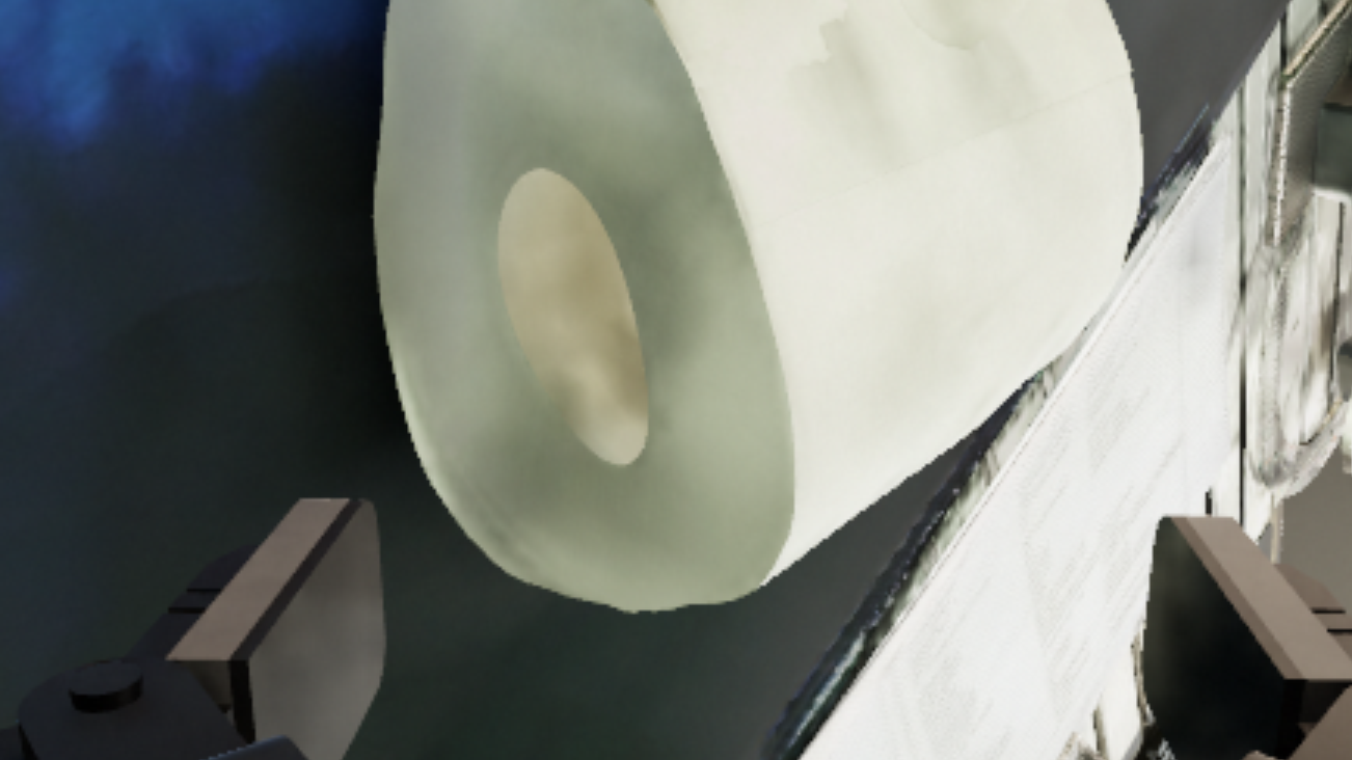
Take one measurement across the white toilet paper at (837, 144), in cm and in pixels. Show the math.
Real span: about 13.7 cm
Edge pixels: (373, 218), (1136, 98)
Span in pixels = sqrt((1136 - 373)^2 + (218 - 98)^2) = 772 px
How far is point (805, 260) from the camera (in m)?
0.19
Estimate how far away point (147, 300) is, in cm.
21.2
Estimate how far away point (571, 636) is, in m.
0.32
